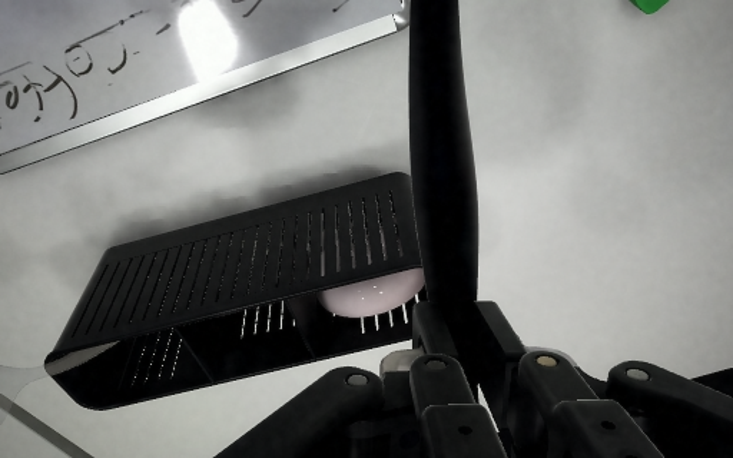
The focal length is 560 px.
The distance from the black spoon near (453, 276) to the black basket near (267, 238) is 23.9 cm.
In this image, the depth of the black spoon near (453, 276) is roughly 16.8 cm.
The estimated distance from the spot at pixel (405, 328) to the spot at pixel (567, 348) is 26.9 cm.
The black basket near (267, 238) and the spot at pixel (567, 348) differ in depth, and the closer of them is the black basket near (267, 238).
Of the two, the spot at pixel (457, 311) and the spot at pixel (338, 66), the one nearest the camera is the spot at pixel (457, 311).
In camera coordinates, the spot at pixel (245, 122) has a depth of 37.9 cm.
